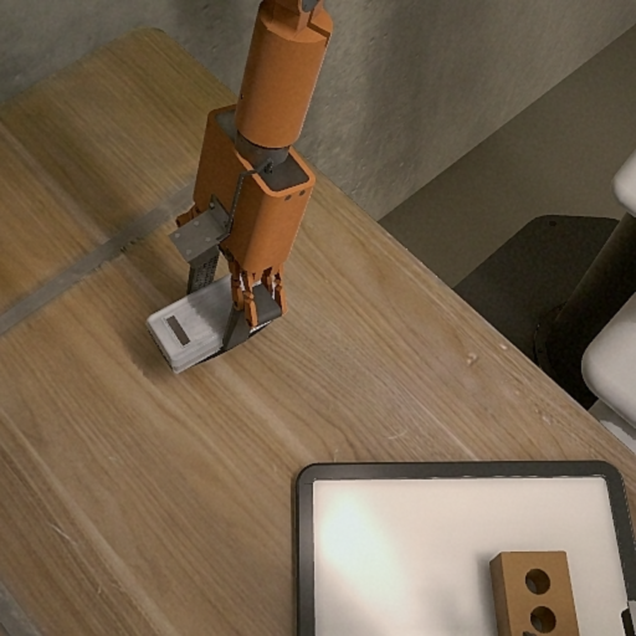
Depth reading at the orange block at (539,564)?
62.8 cm
Depth reading at point (318,109)?
134.6 cm
Depth reading at point (411,227)?
187.4 cm
Depth reading at point (447,471)?
69.1 cm
Depth reading at point (429,189)?
192.8 cm
Depth reading at point (416,367)?
74.9 cm
what is distance of point (220,583) to the camera
65.2 cm
